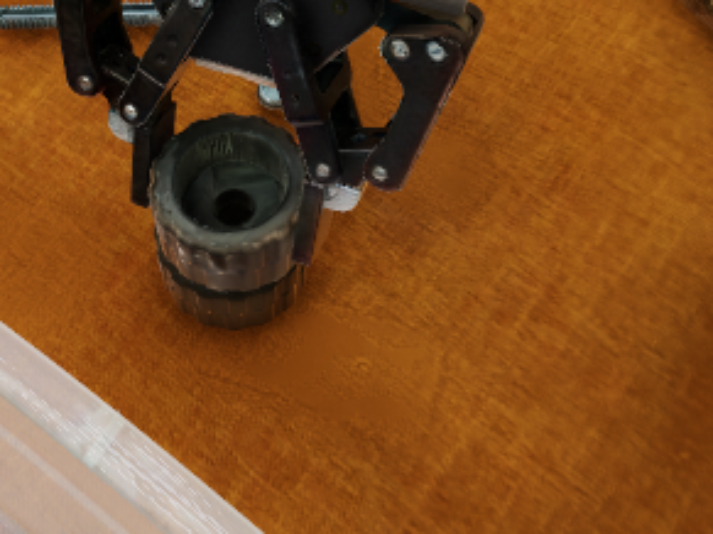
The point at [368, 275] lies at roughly 418 mm from the camera.
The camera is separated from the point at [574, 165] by 445 mm.
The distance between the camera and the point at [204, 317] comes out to 395 mm.
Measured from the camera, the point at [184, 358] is 398 mm away.
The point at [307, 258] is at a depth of 360 mm.
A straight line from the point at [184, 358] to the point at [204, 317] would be 19 mm long.
